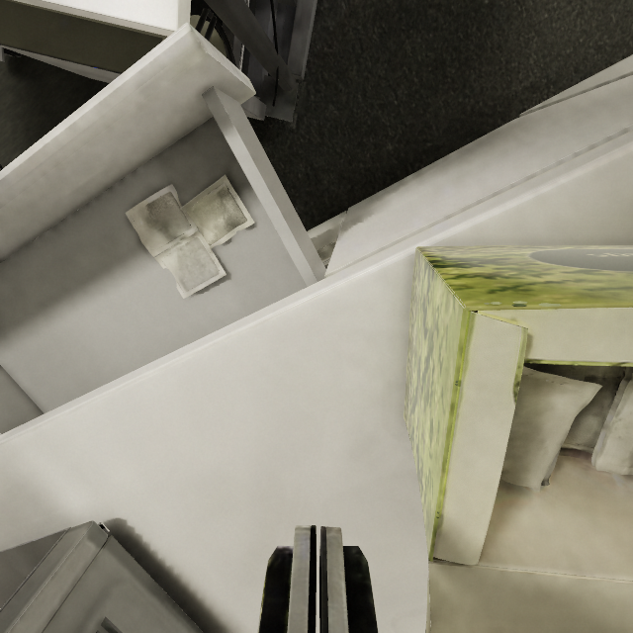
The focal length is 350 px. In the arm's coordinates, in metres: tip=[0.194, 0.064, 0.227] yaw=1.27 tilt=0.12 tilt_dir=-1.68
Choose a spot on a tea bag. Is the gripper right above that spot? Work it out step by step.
Tea bag: pixel (217, 212)
Going straight down, the gripper lands at: (341, 332)
Gap right in the image ≈ -0.159 m
Gap up in the image ≈ 0.068 m
Image right, in the arm's axes = (cos(yaw), sin(yaw)) = (cos(1.27), sin(1.27)) = (0.296, 0.955)
Image up, in the arm's axes = (-sin(yaw), cos(yaw)) = (-0.955, 0.296)
Move = gap right * image right + gap up * image up = -0.159 * (0.296, 0.955) + 0.068 * (-0.955, 0.296) = (-0.112, -0.132) m
Goal = tip + move = (0.194, 0.064) + (-0.112, -0.132) = (0.082, -0.068) m
Distance to move = sqrt((-0.112)^2 + (-0.132)^2) = 0.173 m
Lined up (within 0.02 m)? 0.173 >= 0.02, so no
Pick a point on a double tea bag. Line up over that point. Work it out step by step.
Double tea bag: pixel (191, 250)
Going straight down, the gripper lands at: (341, 332)
Gap right in the image ≈ -0.198 m
Gap up in the image ≈ 0.021 m
Image right, in the arm's axes = (cos(yaw), sin(yaw)) = (cos(1.27), sin(1.27)) = (0.296, 0.955)
Image up, in the arm's axes = (-sin(yaw), cos(yaw)) = (-0.955, 0.296)
Move = gap right * image right + gap up * image up = -0.198 * (0.296, 0.955) + 0.021 * (-0.955, 0.296) = (-0.079, -0.183) m
Goal = tip + move = (0.194, 0.064) + (-0.079, -0.183) = (0.115, -0.119) m
Distance to move = sqrt((-0.079)^2 + (-0.183)^2) = 0.199 m
Lined up to begin with (within 0.02 m)? 0.199 >= 0.02, so no
